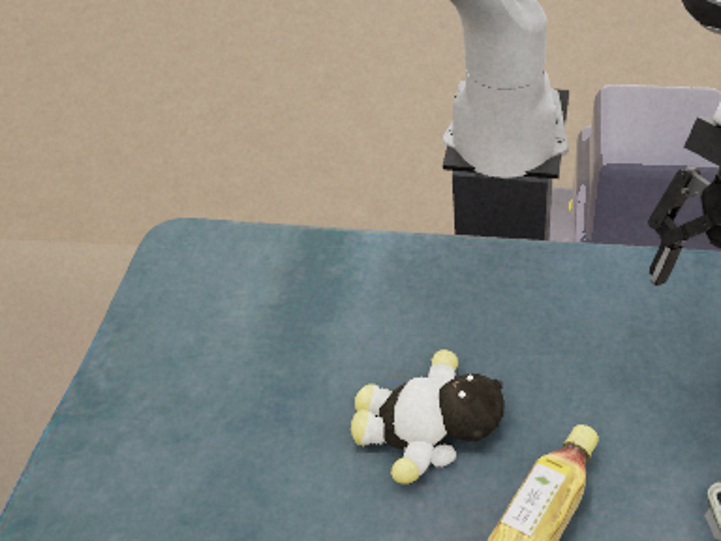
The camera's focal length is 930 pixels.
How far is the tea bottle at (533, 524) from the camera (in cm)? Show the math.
Physical size ~ 6.3 cm
Edge pixels: (507, 509), (559, 539)
Size in pixels = sqrt((559 - 507)**2 + (539 - 509)**2) = 60 px
Distance = focal length * physical size / size in pixels = 930 * 6.3 / 60 = 97.7 cm
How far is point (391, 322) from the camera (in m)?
1.175
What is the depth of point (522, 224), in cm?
141.2
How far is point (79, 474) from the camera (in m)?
1.037
